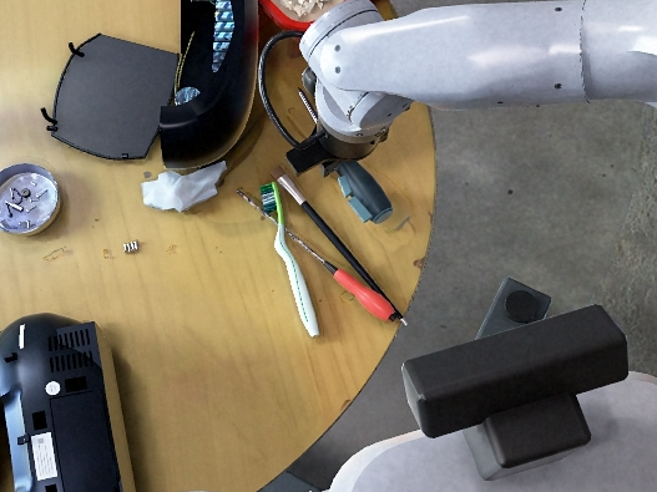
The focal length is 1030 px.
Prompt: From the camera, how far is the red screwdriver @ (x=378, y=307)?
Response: 1.14 metres

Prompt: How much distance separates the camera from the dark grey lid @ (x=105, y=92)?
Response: 1.24 metres

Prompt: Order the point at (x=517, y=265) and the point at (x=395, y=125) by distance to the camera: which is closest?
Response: the point at (x=395, y=125)

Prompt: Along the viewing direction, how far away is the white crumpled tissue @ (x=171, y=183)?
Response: 1.19 metres

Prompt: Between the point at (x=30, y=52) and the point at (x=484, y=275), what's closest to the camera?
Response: the point at (x=30, y=52)

